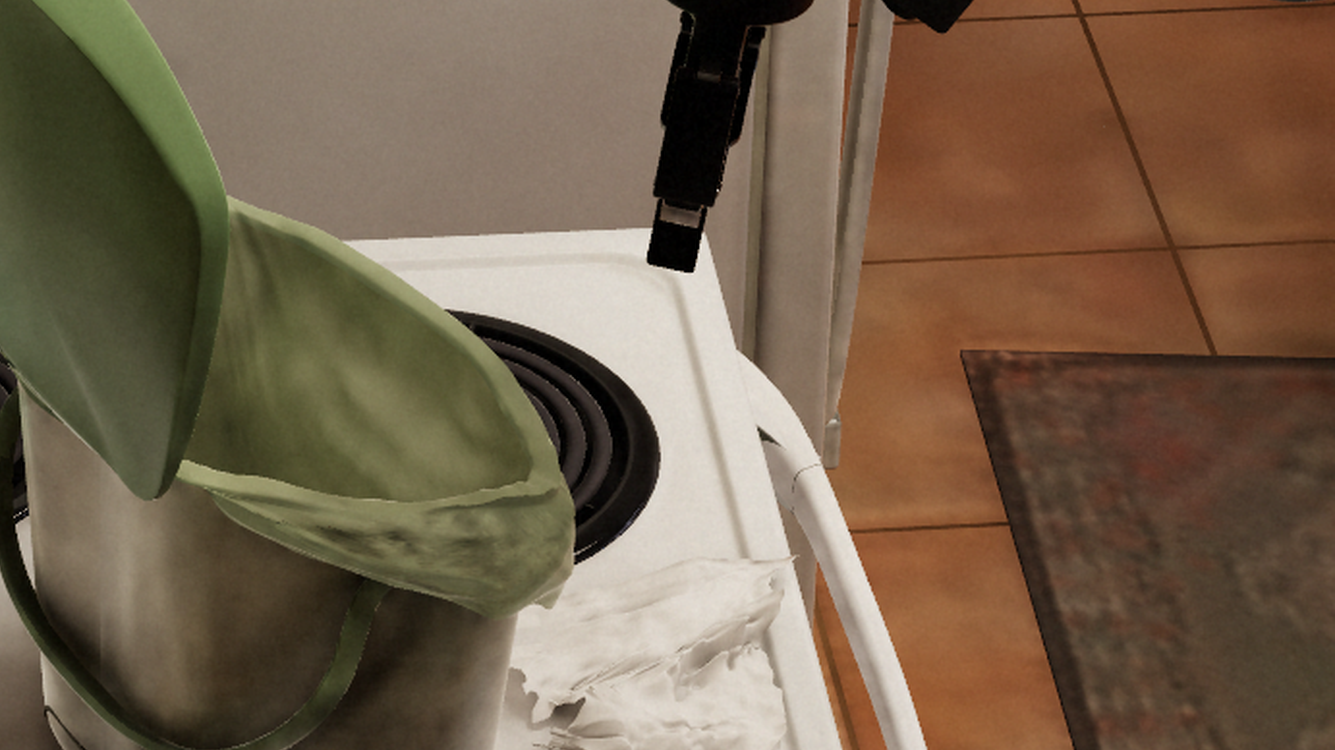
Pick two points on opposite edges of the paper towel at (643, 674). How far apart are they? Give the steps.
Physical span ≈ 12.0 cm
Opposite edges: (513, 668), (772, 680)
Span in pixels = √((772 − 513)² + (680 − 668)²) = 259 px
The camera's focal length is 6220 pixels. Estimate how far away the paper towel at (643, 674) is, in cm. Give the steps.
Distance from the camera = focal length × physical span ÷ span in pixels = 6220 × 12.0 ÷ 259 = 288.2 cm
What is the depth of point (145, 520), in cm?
264.2
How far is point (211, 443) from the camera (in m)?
2.84
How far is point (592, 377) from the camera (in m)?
3.06
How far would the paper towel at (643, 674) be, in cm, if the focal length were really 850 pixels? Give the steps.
Distance from the camera = focal length × physical span ÷ span in pixels = 850 × 12.0 ÷ 259 = 39.4 cm
